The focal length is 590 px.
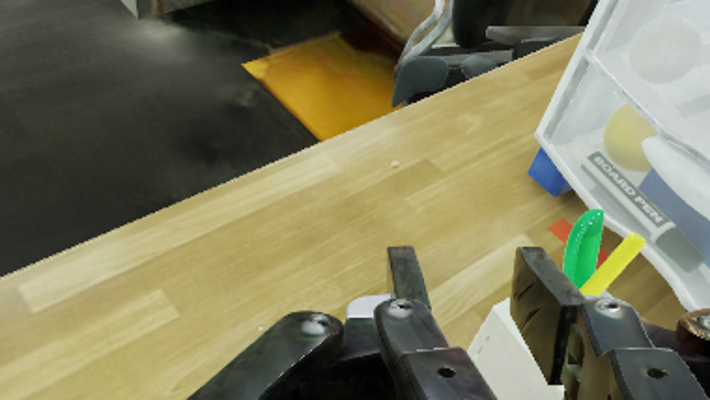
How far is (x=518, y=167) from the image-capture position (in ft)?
1.789

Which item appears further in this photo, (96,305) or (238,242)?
(238,242)

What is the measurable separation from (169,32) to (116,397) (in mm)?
1805

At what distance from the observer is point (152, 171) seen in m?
1.524

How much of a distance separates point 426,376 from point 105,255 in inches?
14.73

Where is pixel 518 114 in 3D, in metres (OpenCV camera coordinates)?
(0.161, -0.083, 0.601)

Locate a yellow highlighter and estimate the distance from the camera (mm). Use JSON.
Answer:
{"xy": [593, 283], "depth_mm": 311}

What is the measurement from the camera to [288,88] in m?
1.842

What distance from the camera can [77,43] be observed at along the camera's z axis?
185.3 cm

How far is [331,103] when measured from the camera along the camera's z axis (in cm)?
182.0

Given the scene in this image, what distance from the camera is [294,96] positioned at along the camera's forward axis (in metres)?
1.820

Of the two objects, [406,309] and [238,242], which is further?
[238,242]

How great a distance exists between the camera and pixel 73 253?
16.25 inches

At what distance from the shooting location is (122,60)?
1.825 meters

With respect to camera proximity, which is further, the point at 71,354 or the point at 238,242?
the point at 238,242

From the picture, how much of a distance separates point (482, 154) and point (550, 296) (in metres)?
0.424

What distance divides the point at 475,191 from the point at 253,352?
0.428m

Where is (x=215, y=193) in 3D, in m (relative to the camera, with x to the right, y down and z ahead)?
(-0.111, -0.005, 0.472)
